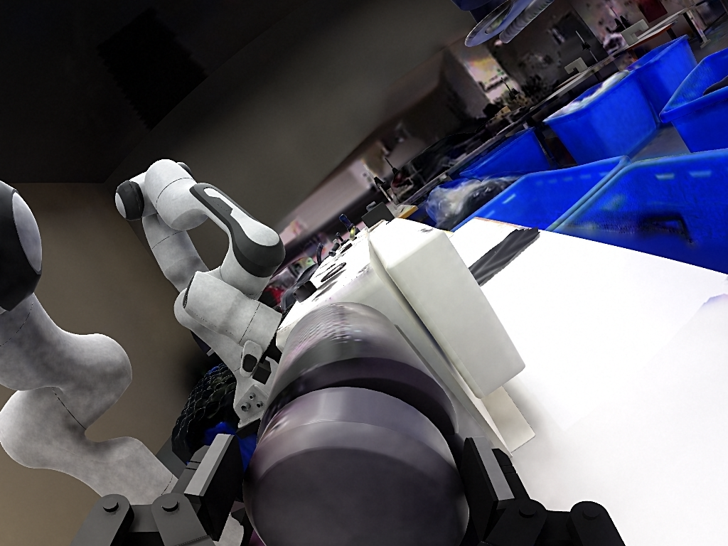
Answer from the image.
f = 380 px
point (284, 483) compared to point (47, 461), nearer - Point (284, 483)
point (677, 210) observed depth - 955 mm
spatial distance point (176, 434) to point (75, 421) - 1398 mm
